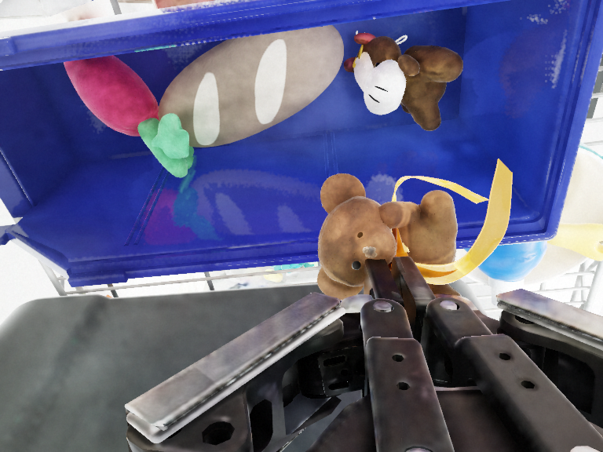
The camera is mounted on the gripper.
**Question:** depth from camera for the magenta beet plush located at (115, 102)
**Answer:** Around 27.7 centimeters.

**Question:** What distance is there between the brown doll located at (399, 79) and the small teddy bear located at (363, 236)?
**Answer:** My estimate is 14.3 centimeters.

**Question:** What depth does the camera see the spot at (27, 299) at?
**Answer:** 118.7 centimeters.

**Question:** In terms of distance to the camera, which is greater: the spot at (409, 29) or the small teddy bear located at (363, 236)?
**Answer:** Looks like the spot at (409, 29).

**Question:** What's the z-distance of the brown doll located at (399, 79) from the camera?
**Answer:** The brown doll located at (399, 79) sits about 26.9 centimeters away.

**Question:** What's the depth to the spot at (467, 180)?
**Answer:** 27.2 centimeters or so.

